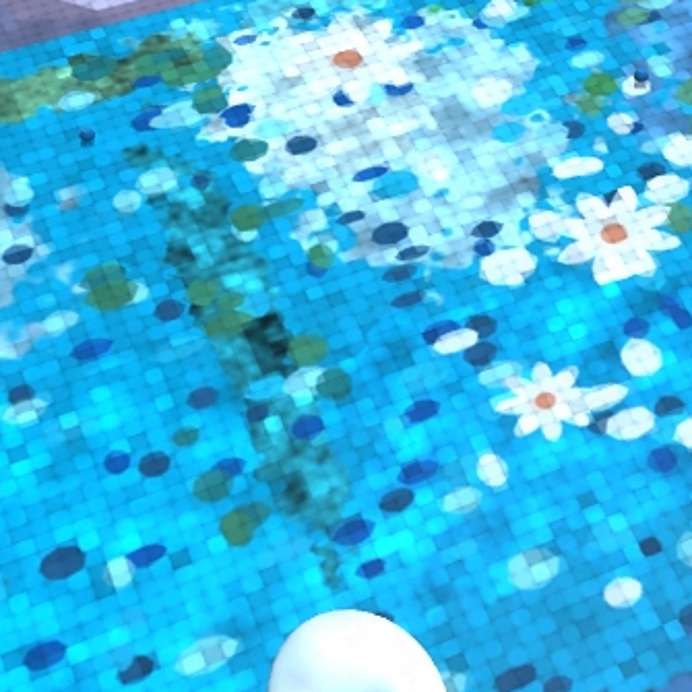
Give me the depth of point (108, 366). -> 231 mm.
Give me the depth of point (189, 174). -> 257 mm.
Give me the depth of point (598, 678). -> 197 mm.
